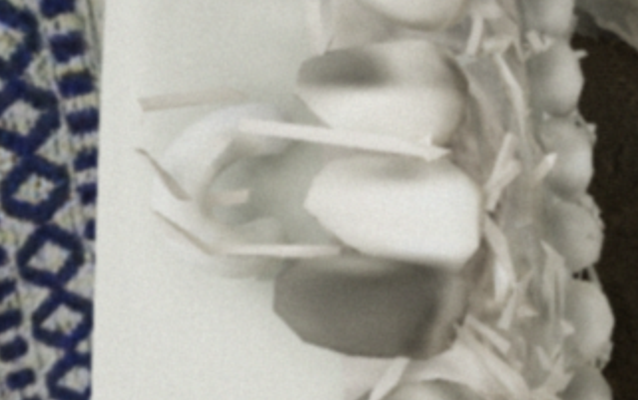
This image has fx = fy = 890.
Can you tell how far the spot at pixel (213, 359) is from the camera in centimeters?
16.0

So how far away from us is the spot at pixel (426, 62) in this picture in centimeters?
14.5

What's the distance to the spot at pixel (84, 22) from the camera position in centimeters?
49.3

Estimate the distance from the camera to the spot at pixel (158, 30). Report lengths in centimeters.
17.6

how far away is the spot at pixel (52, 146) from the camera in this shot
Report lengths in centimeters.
50.4

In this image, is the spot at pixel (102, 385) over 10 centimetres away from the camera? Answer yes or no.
yes

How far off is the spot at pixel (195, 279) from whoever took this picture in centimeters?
16.4

